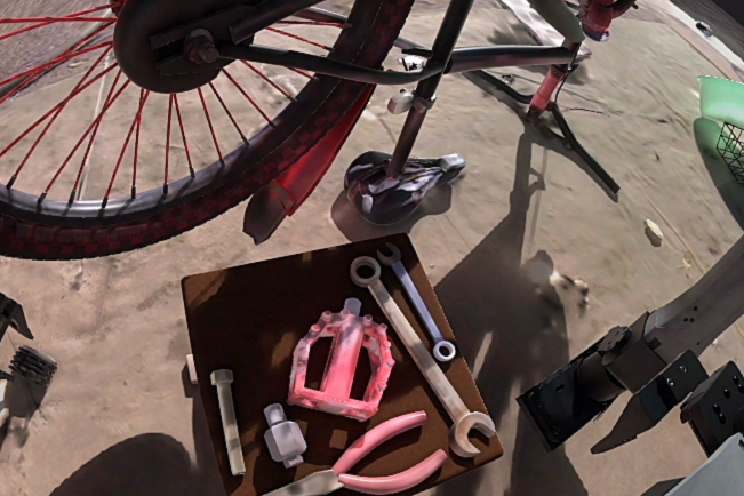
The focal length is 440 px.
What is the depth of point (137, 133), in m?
0.344
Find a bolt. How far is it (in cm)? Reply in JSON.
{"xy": [230, 426], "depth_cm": 28.6}
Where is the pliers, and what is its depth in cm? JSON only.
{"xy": [292, 492], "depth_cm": 26.9}
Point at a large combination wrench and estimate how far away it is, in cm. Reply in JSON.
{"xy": [437, 381], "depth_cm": 33.9}
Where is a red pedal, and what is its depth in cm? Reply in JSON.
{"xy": [334, 393], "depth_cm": 30.0}
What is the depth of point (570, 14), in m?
0.647
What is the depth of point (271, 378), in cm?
32.3
